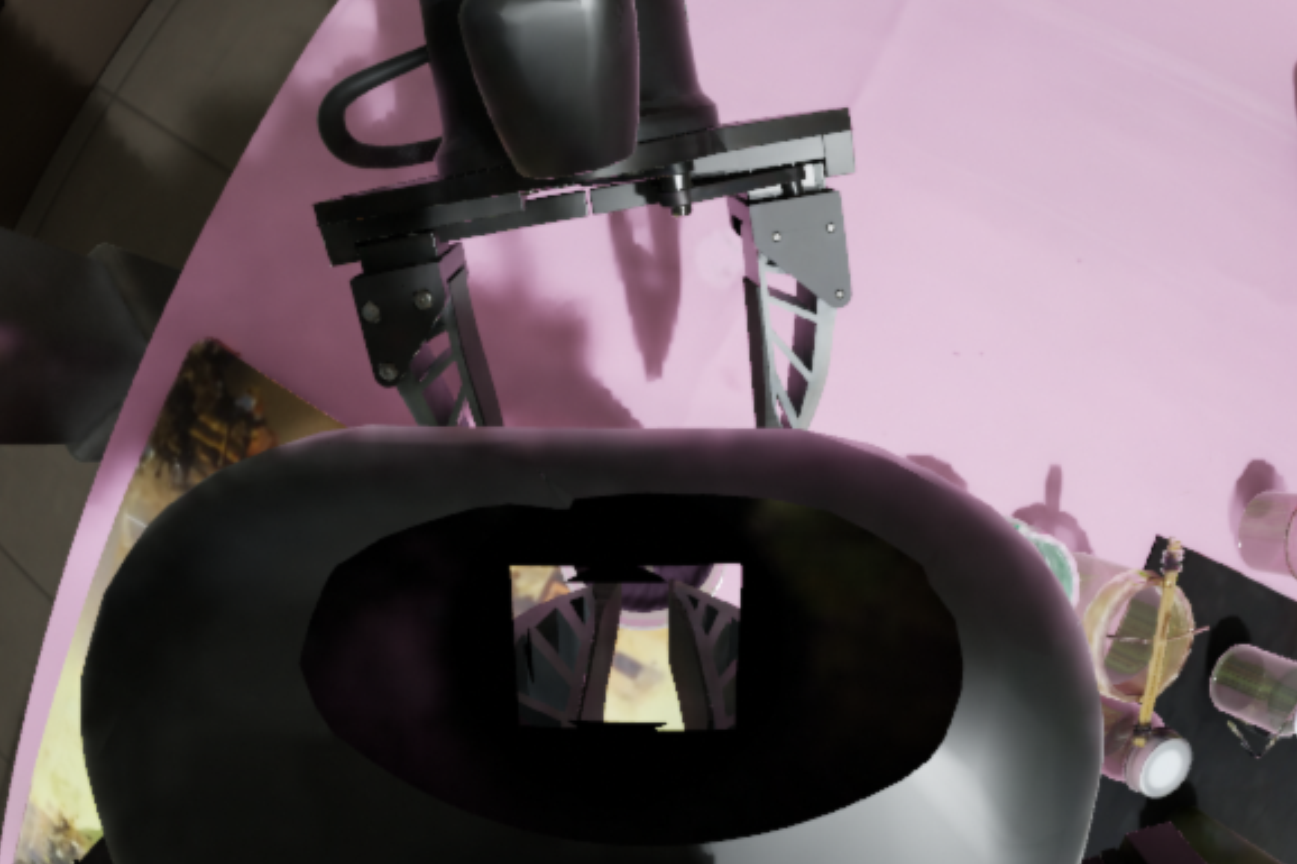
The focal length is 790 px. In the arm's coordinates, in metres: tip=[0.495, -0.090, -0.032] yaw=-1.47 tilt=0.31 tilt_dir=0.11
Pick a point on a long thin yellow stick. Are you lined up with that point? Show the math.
Long thin yellow stick: pixel (1176, 557)
Where the gripper would land: (643, 588)
Offset right in the image ≈ 0.209 m
Offset up in the image ≈ -0.013 m, ignoring height (the point only appears above the landing spot because of the viewpoint)
Image right, in the arm's axes = (cos(yaw), sin(yaw)) = (cos(-1.47), sin(-1.47)) = (0.101, -0.995)
Image up, in the arm's axes = (-sin(yaw), cos(yaw)) = (0.995, 0.101)
Move = offset right * image right + offset up * image up = 0.209 * (0.101, -0.995) + (-0.013) * (0.995, 0.101) = (0.008, -0.209) m
Goal = tip + move = (0.495, -0.090) + (0.008, -0.209) = (0.503, -0.299) m
Length of the move = sqrt(0.008^2 + (-0.209)^2) = 0.209 m
Lined up (within 0.02 m)? 0.209 >= 0.02, so no
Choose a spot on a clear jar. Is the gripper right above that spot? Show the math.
Clear jar: pixel (1277, 541)
Where the gripper would land: (643, 588)
Offset right in the image ≈ 0.316 m
Offset up in the image ≈ -0.024 m, ignoring height (the point only appears above the landing spot because of the viewpoint)
Image right, in the arm's axes = (cos(yaw), sin(yaw)) = (cos(-1.47), sin(-1.47)) = (0.101, -0.995)
Image up, in the arm's axes = (-sin(yaw), cos(yaw)) = (0.995, 0.101)
Move = offset right * image right + offset up * image up = 0.316 * (0.101, -0.995) + (-0.024) * (0.995, 0.101) = (0.008, -0.317) m
Goal = tip + move = (0.495, -0.090) + (0.008, -0.317) = (0.503, -0.407) m
Length of the move = sqrt(0.008^2 + (-0.317)^2) = 0.317 m
Lined up (within 0.02 m)? 0.317 >= 0.02, so no
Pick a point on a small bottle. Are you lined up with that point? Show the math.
Small bottle: pixel (1257, 678)
Where the gripper would land: (643, 588)
Offset right in the image ≈ 0.306 m
Offset up in the image ≈ -0.093 m
Image right, in the arm's axes = (cos(yaw), sin(yaw)) = (cos(-1.47), sin(-1.47)) = (0.101, -0.995)
Image up, in the arm's axes = (-sin(yaw), cos(yaw)) = (0.995, 0.101)
Move = offset right * image right + offset up * image up = 0.306 * (0.101, -0.995) + (-0.093) * (0.995, 0.101) = (-0.062, -0.314) m
Goal = tip + move = (0.495, -0.090) + (-0.062, -0.314) = (0.433, -0.404) m
Length of the move = sqrt((-0.062)^2 + (-0.314)^2) = 0.320 m
Lined up (within 0.02 m)? 0.320 >= 0.02, so no
